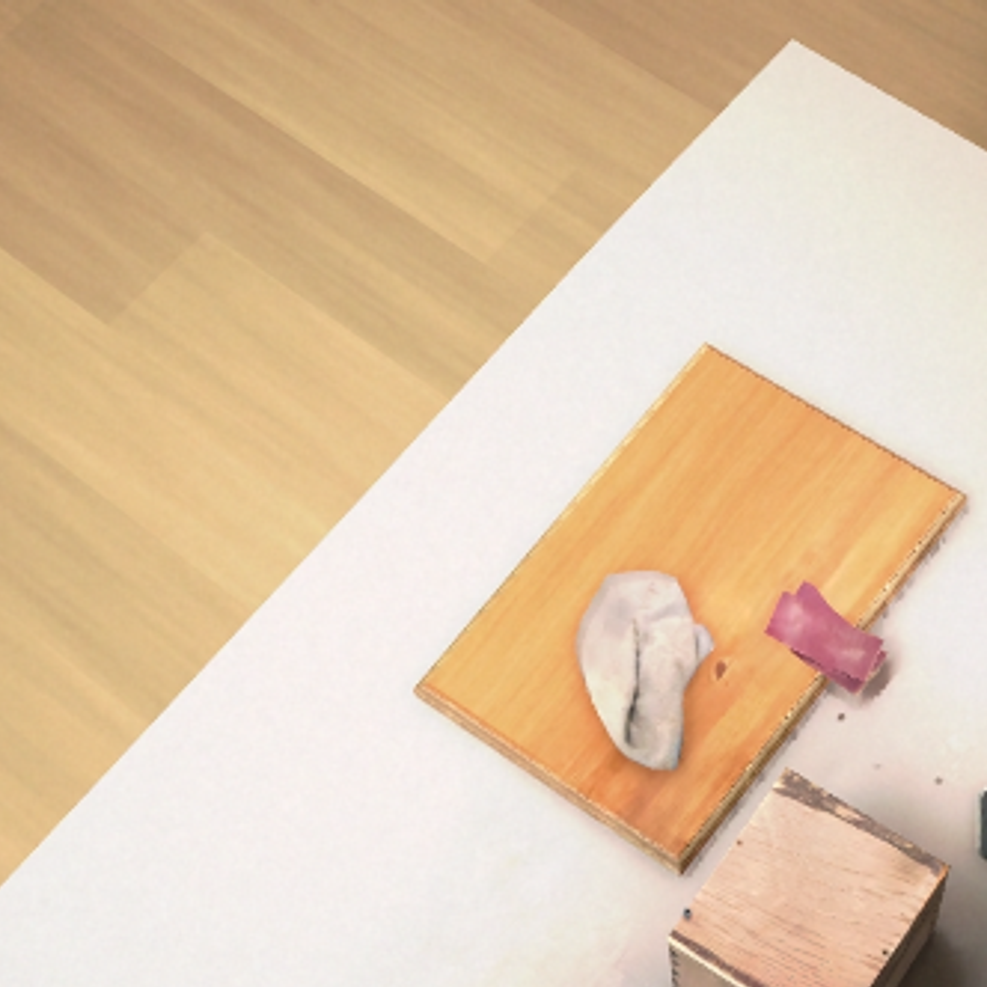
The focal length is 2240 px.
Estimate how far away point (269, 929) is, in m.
1.901
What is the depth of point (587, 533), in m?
2.018
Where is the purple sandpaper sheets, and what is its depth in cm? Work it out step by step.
Position in the image: (845, 643)
Edge pixels: (779, 601), (874, 674)
Apparent size = sqrt((874 - 779)^2 + (674 - 601)^2) = 120 px
Real size ≈ 10.7 cm
Distance from the camera = focal length * real size / apparent size = 2240 * 10.7 / 120 = 199.7 cm
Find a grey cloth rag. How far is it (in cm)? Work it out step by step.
Position in the image: (652, 658)
Edge pixels: (576, 646), (689, 680)
Apparent size = sqrt((689 - 576)^2 + (680 - 646)^2) = 118 px
Real size ≈ 10.2 cm
Distance from the camera = focal length * real size / apparent size = 2240 * 10.2 / 118 = 193.6 cm
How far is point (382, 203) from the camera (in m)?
3.052
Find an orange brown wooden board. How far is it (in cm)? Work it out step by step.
Position in the image: (744, 515)
Edge pixels: (546, 784), (829, 414)
Apparent size = sqrt((829 - 546)^2 + (784 - 414)^2) = 466 px
Real size ≈ 43.6 cm
Distance from the camera = focal length * real size / apparent size = 2240 * 43.6 / 466 = 209.6 cm
